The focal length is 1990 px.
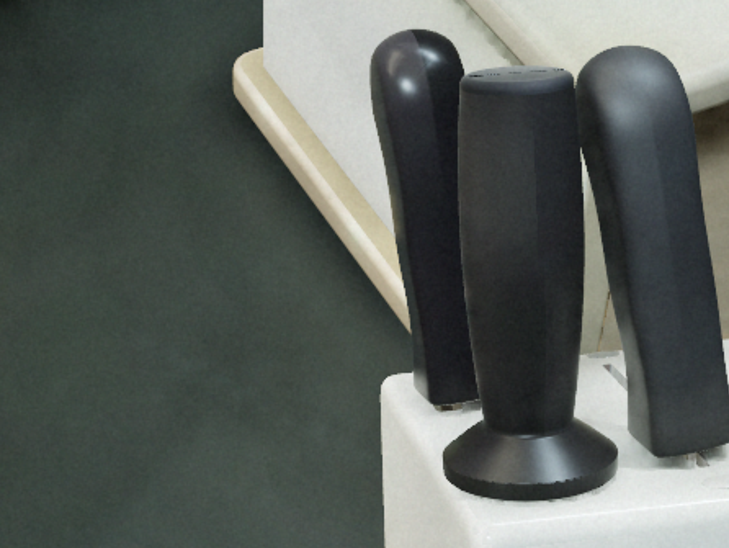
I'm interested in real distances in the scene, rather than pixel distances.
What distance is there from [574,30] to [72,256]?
0.16 m

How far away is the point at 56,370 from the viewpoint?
44.3 centimetres

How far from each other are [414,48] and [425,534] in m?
0.07

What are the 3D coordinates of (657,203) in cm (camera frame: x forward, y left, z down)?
(25.5, -3.8, -0.9)

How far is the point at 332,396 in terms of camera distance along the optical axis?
0.44 meters

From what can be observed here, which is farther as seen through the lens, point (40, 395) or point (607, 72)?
point (40, 395)

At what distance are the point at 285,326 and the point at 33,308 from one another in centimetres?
5.8

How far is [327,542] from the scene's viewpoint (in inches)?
16.30

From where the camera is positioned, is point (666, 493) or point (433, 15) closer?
point (666, 493)

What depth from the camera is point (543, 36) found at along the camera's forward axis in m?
0.36

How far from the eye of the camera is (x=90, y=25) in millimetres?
527

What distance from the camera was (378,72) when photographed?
0.28m

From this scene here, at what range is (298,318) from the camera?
457 mm

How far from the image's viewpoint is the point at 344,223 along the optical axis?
0.47 m

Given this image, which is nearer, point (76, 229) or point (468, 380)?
point (468, 380)

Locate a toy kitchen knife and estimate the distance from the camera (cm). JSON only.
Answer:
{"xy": [677, 390], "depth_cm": 26.0}

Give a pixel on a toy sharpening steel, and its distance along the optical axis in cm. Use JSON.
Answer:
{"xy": [535, 210], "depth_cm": 24.7}

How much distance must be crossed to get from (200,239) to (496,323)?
229 mm

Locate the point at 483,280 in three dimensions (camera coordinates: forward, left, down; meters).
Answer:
(0.252, -0.015, 0.001)
